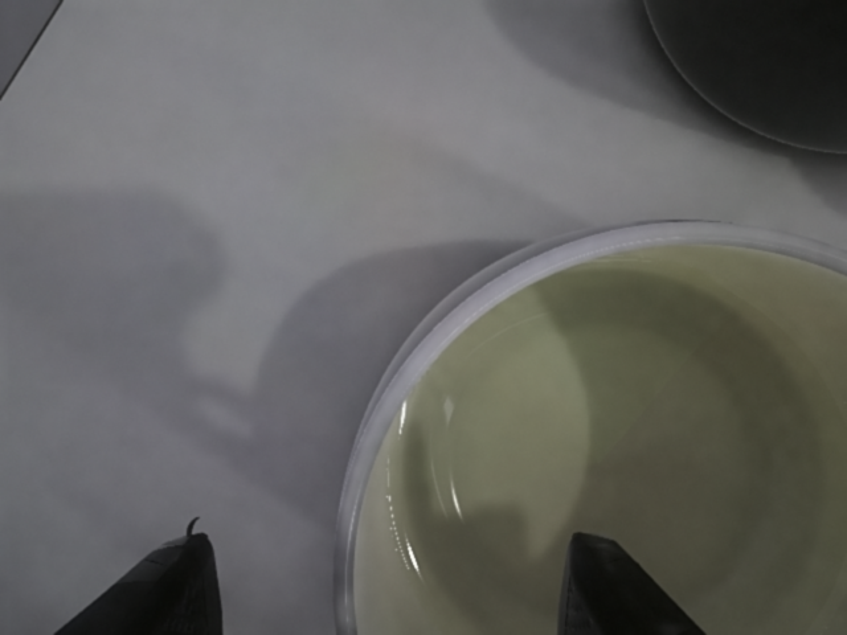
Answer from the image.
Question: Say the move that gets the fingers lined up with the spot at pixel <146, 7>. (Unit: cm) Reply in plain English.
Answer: To line the gripper up with the spot at pixel <146, 7>, it should move 6.6 centimeters to the left and 8.0 centimeters up.

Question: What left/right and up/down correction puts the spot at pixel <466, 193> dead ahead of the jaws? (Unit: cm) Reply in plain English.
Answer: The gripper is lined up with the spot at pixel <466, 193> once it moves 1.4 centimeters to the right and 3.7 centimeters up.

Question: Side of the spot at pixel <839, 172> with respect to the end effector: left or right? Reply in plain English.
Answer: To grasp the spot at pixel <839, 172>, the jaws have to slide right.

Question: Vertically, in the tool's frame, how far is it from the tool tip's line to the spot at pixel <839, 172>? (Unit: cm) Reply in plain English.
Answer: The end-effector-frame vertical offset from the gripper line to the spot at pixel <839, 172> comes out to 4.3 centimeters up.

